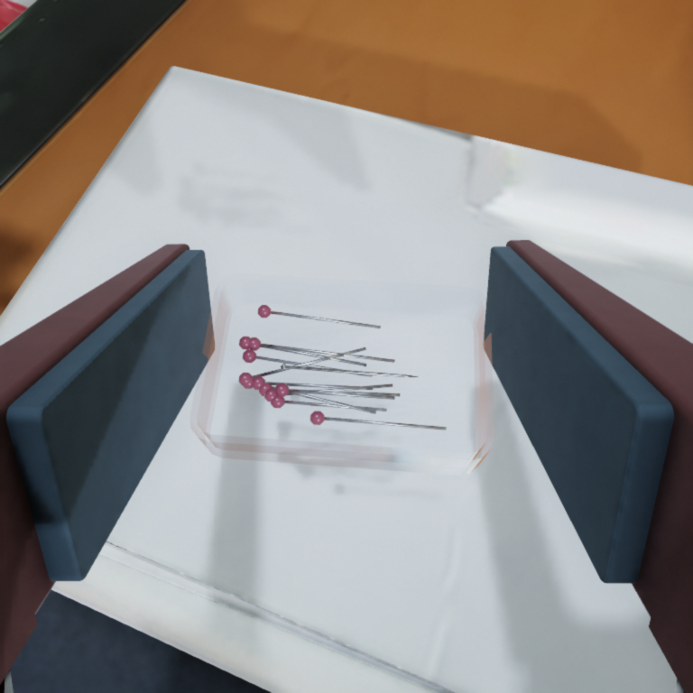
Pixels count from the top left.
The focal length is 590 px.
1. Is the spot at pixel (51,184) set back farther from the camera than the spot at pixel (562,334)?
Yes
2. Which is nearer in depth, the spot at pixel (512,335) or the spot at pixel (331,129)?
spot at pixel (512,335)
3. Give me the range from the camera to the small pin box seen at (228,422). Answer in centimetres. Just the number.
10.7
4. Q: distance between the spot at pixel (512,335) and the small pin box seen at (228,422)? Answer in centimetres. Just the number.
5.2
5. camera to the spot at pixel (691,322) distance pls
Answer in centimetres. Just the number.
15.1
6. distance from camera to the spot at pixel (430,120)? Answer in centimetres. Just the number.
25.6
